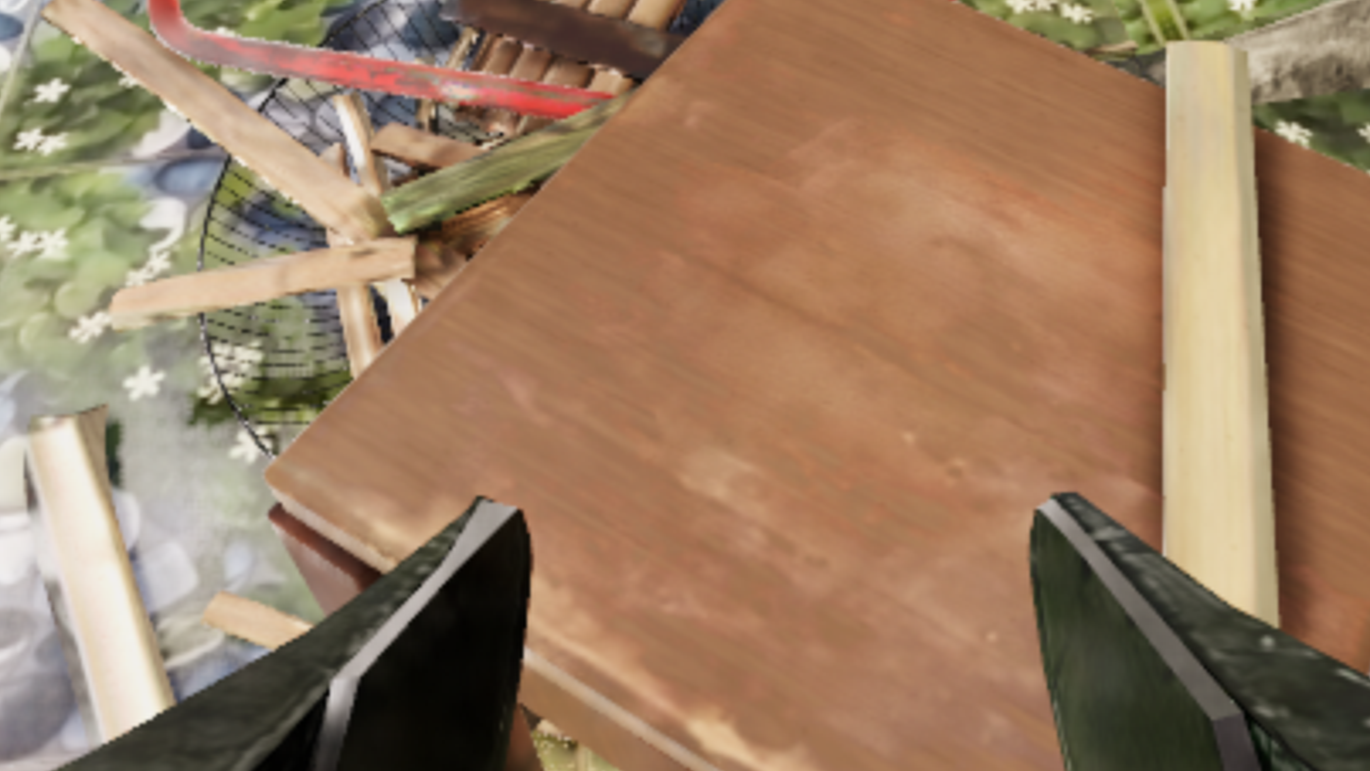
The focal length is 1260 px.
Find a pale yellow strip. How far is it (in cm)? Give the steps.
Pixel: (1208, 164)
Edges: (1166, 337), (1263, 332)
Size in pixels = sqrt((1263 - 1166)^2 + (337 - 332)^2) = 97 px
Real size: about 2.3 cm
Distance from the camera = focal length * real size / size in pixels = 1260 * 2.3 / 97 = 29.9 cm
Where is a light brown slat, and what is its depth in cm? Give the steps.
Pixel: (253, 287)
Edges: (112, 310), (414, 253)
Size in pixels = sqrt((414 - 112)^2 + (310 - 253)^2) = 307 px
Real size: about 16.9 cm
Distance from the camera = focal length * real size / size in pixels = 1260 * 16.9 / 307 = 69.4 cm
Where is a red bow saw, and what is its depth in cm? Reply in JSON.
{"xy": [409, 83], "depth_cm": 79.1}
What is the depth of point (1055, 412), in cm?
28.2
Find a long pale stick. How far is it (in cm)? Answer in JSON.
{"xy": [137, 674], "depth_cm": 62.0}
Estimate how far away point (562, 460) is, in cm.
27.7
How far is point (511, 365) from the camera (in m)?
0.29
